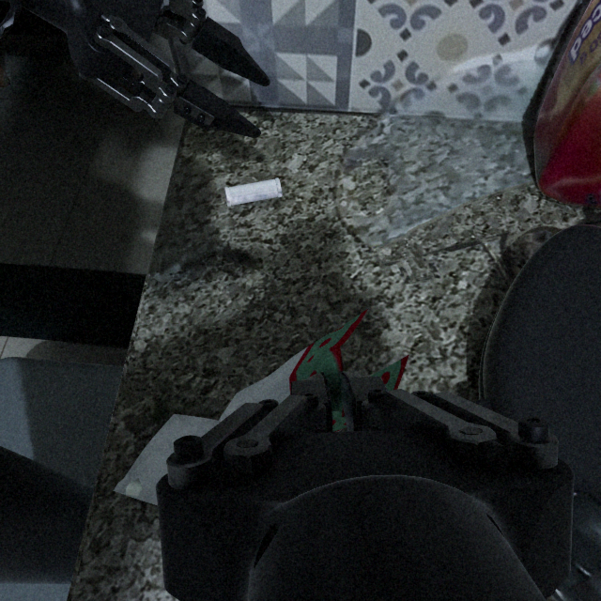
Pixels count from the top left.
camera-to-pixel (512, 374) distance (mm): 357
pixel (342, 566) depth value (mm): 71
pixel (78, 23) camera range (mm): 307
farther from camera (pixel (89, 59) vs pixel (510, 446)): pixel (89, 59)
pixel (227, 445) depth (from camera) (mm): 124
